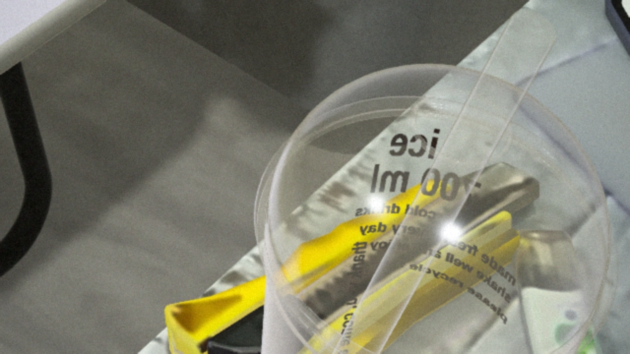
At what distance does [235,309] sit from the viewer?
570 millimetres

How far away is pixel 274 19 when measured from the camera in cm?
98.6

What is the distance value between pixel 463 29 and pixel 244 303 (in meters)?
0.49

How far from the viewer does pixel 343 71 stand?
98.3 cm

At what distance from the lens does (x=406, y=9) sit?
95.5cm

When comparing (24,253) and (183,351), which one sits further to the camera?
(24,253)

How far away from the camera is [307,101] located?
1.01 meters

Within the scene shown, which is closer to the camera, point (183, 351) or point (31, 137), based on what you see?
point (183, 351)

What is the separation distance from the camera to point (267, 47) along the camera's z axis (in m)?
1.00

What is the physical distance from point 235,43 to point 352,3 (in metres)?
0.10

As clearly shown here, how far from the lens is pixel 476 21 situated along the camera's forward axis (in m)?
1.05

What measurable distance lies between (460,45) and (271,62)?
0.12 meters

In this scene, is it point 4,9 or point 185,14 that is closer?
point 4,9

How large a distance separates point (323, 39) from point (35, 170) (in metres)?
0.18

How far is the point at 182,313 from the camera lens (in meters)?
0.57

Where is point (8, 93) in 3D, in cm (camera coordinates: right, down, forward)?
(-16.3, -4.4, 90.8)

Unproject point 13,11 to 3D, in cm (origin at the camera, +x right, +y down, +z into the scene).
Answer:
(-13.1, -7.2, 74.3)
